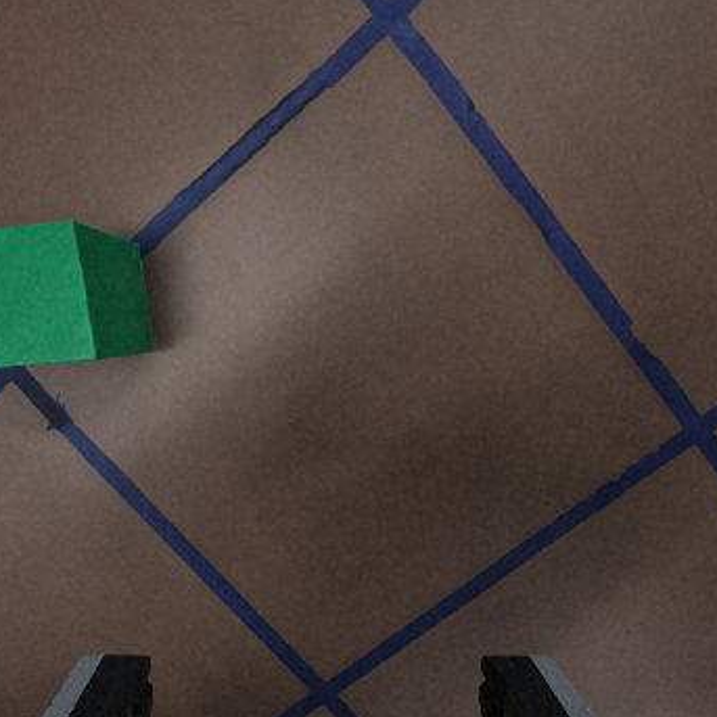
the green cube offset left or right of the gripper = 9.5 centimetres left.
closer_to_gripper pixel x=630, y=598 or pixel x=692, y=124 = Pixel x=630, y=598.
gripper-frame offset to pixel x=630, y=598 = 16.9 centimetres right, then 6.3 centimetres down, then 10.5 centimetres forward.
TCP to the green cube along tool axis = 5.6 centimetres.
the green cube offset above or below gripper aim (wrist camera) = 9.7 centimetres up.
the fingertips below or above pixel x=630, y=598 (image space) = Below.
